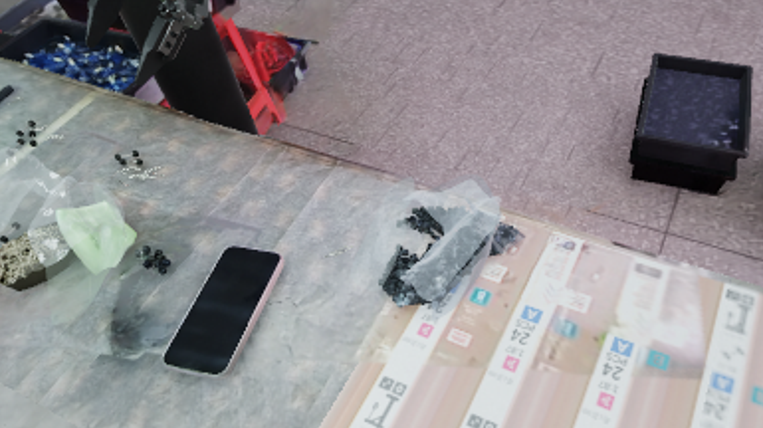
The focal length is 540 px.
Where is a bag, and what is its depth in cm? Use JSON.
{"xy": [405, 262], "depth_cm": 60.7}
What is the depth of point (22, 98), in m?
0.86
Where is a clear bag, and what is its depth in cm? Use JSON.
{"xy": [46, 207], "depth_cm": 58.0}
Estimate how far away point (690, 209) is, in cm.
163.2
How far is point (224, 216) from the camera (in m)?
0.69
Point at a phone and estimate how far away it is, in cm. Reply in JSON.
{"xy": [230, 280], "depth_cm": 61.3}
